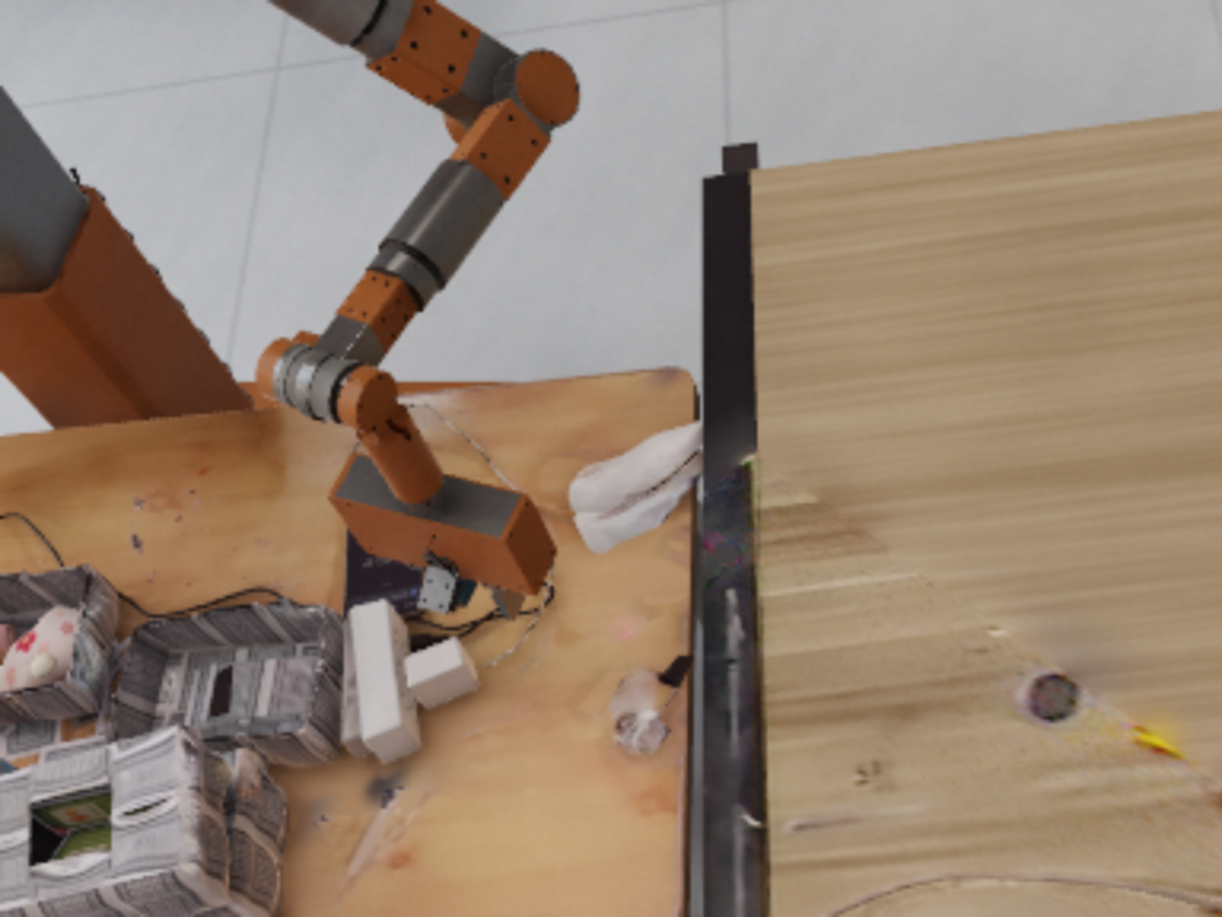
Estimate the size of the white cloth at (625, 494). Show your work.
Real size ≈ 13.1 cm
Endpoints: (576, 519), (703, 456)
Apparent size = √((703 − 576)² + (519 − 456)²) = 142 px
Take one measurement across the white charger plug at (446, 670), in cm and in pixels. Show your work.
Real size ≈ 5.8 cm
Endpoints: (407, 686), (470, 661)
Apparent size = √((470 − 407)² + (686 − 661)²) = 68 px
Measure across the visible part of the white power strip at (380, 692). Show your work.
Real size ≈ 14.0 cm
Endpoints: (380, 602), (380, 760)
Apparent size = 760 − 602 = 158 px
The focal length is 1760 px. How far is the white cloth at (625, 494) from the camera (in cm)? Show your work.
Distance from the camera = focal length × real size / apparent size = 1760 × 13.1 / 142 = 162.4 cm
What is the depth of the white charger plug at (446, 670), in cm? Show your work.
Distance from the camera = focal length × real size / apparent size = 1760 × 5.8 / 68 = 150.1 cm
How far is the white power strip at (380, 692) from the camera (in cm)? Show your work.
Distance from the camera = focal length × real size / apparent size = 1760 × 14.0 / 158 = 155.9 cm
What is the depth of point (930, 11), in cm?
299.7
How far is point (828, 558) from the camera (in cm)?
155.1
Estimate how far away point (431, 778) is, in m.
1.52
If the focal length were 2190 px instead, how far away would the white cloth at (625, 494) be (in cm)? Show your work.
Distance from the camera = focal length × real size / apparent size = 2190 × 13.1 / 142 = 202.0 cm
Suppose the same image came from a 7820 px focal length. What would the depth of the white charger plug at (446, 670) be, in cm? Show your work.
Distance from the camera = focal length × real size / apparent size = 7820 × 5.8 / 68 = 667.0 cm
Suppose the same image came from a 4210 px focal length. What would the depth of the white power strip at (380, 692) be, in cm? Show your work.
Distance from the camera = focal length × real size / apparent size = 4210 × 14.0 / 158 = 373.0 cm
